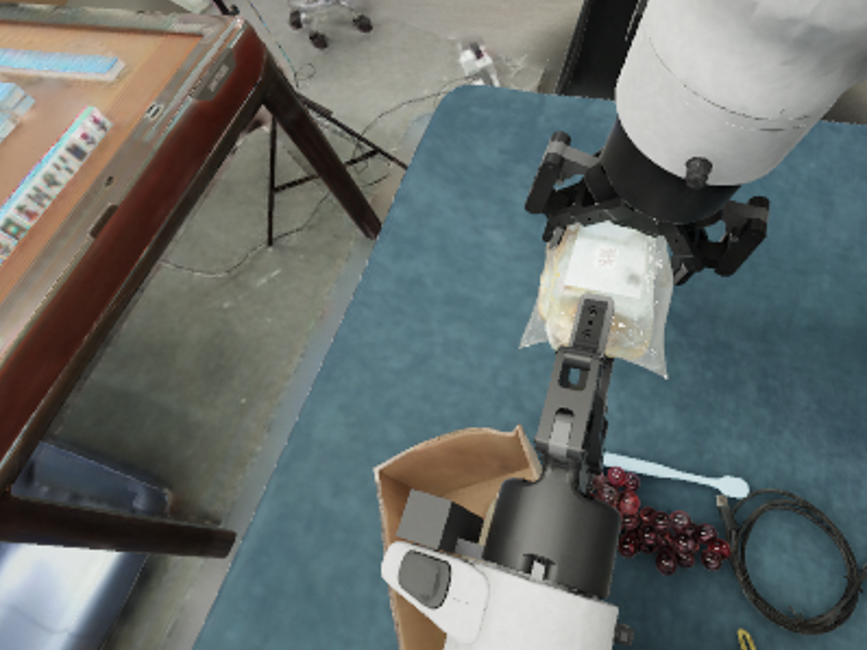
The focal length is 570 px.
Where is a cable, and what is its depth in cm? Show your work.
Position in the image: (817, 627)
Opposite edges: (748, 599), (820, 511)
Apparent span = √((820 − 748)² + (599 − 511)²) = 114 px
Real span ≈ 11.2 cm
Distance = focal length × real span ÷ apparent span = 570 × 11.2 ÷ 114 = 56.0 cm
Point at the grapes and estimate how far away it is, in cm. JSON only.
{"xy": [685, 552], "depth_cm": 53.4}
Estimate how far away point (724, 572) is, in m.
0.55
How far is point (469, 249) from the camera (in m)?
0.78
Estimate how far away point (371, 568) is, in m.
0.60
